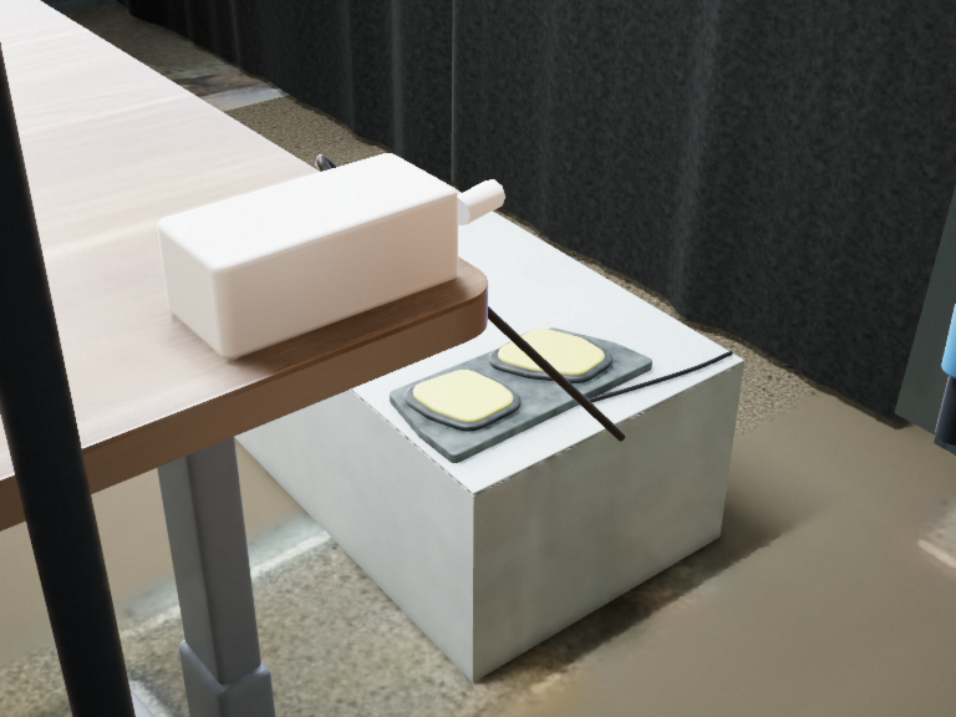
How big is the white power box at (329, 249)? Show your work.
True size: about 14.7 cm
Endpoints: (167, 297), (458, 213)
Apparent size = sqrt((458 - 167)^2 + (297 - 213)^2) = 303 px
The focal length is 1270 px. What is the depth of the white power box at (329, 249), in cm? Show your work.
Depth = focal length * true size / apparent size = 1270 * 14.7 / 303 = 61.6 cm
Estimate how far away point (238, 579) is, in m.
1.01
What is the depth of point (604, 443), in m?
1.51
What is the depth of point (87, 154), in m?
0.78
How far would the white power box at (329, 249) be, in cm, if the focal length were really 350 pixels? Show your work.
Depth = focal length * true size / apparent size = 350 * 14.7 / 303 = 17.0 cm
